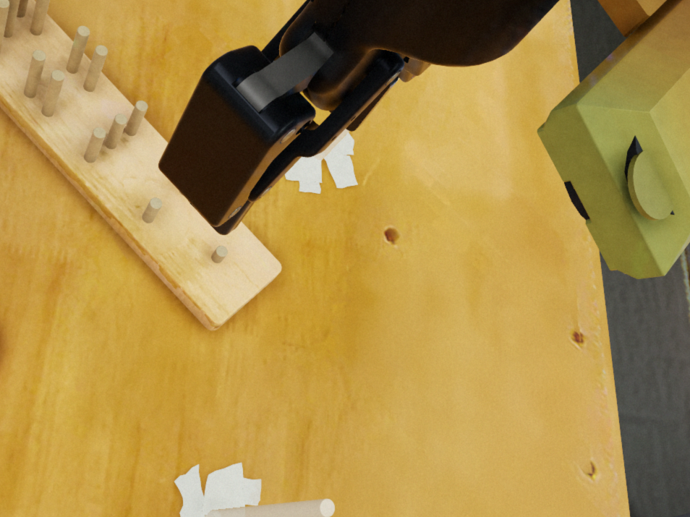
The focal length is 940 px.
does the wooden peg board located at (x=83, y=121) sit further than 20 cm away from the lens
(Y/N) Y
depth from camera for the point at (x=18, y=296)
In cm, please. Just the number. 44.4
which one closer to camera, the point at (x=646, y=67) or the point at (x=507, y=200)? point at (x=646, y=67)
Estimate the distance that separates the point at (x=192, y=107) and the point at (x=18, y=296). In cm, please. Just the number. 22.3
